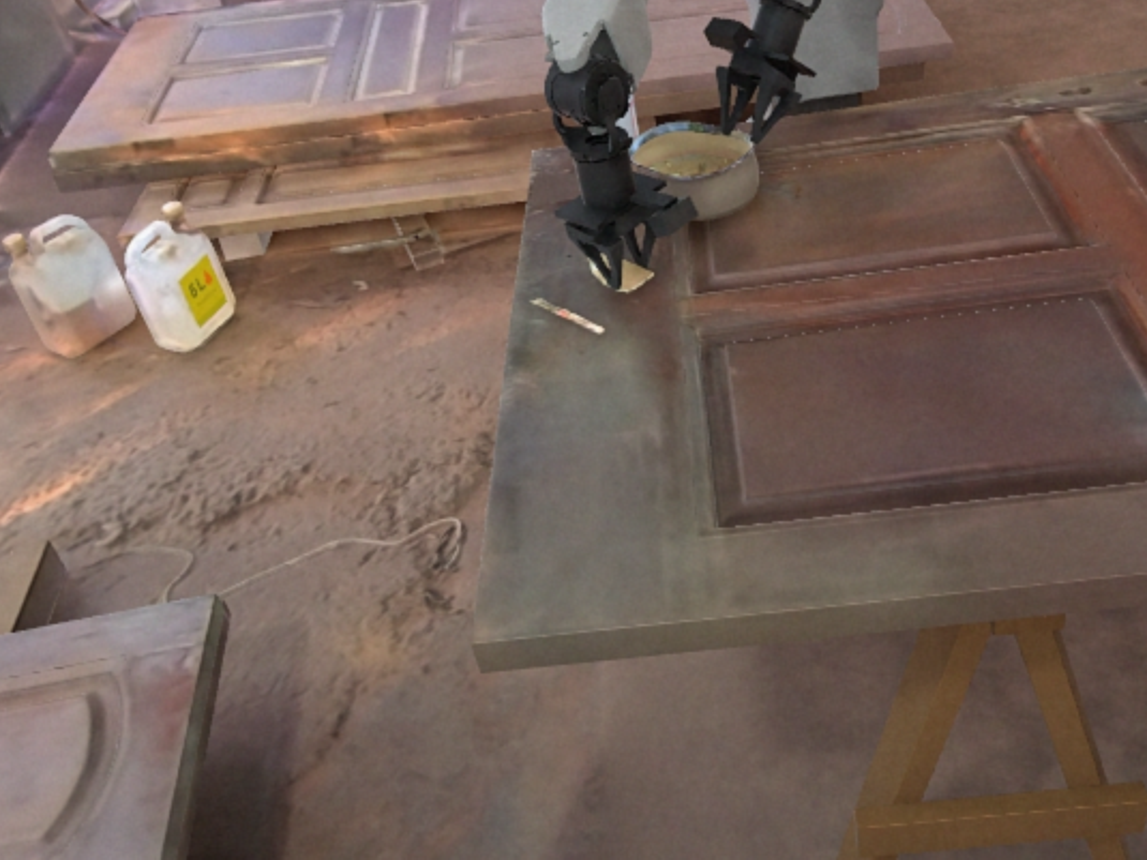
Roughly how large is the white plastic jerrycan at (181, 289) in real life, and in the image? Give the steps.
Actual size ≈ 28.1 cm
Endpoints: (150, 225), (206, 338)
Apparent size = √((206 - 150)² + (338 - 225)²) = 126 px
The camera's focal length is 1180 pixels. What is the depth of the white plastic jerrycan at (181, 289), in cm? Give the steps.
Depth = focal length × actual size / apparent size = 1180 × 28.1 / 126 = 263.2 cm
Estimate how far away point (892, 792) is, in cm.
124.0
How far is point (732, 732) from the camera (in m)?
1.69
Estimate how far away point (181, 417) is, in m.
2.46
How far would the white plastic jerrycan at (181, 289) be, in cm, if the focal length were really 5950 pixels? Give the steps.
Depth = focal length × actual size / apparent size = 5950 × 28.1 / 126 = 1326.9 cm
